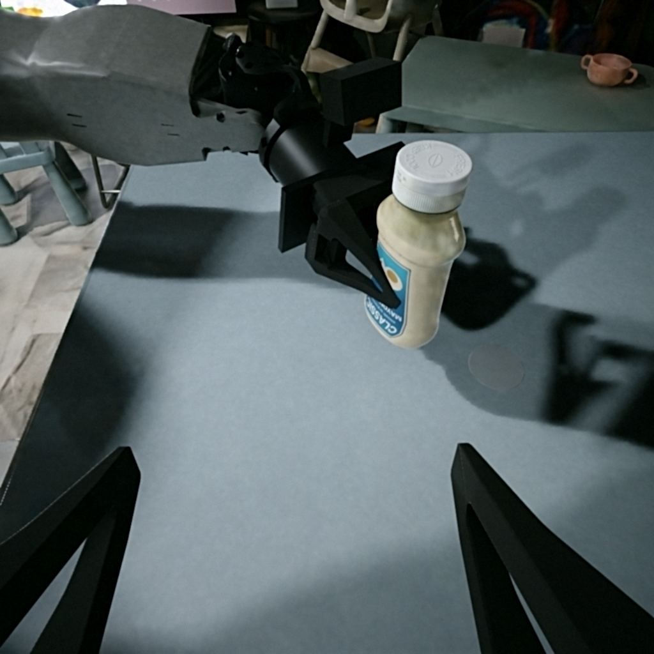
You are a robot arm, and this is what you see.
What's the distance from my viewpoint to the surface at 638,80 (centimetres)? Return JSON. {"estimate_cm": 134.1}
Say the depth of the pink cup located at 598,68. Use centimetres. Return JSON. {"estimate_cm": 128.7}
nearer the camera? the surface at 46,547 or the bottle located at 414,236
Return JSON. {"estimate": "surface at 46,547"}
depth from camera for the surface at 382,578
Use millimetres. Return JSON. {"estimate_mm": 289}
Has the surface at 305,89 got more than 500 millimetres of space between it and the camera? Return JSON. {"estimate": false}
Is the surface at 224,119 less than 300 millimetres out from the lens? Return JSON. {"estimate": false}
